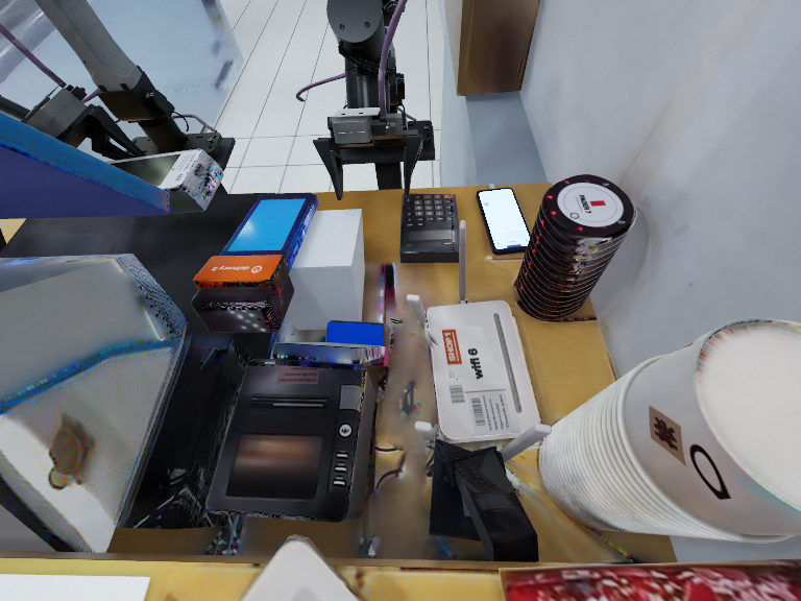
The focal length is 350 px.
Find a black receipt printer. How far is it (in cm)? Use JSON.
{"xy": [302, 416], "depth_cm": 36.7}
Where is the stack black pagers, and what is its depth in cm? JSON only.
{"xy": [573, 200], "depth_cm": 40.6}
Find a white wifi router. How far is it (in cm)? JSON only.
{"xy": [470, 382], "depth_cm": 45.9}
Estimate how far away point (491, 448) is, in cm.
39.2
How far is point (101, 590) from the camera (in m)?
0.221
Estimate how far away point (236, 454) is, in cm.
35.2
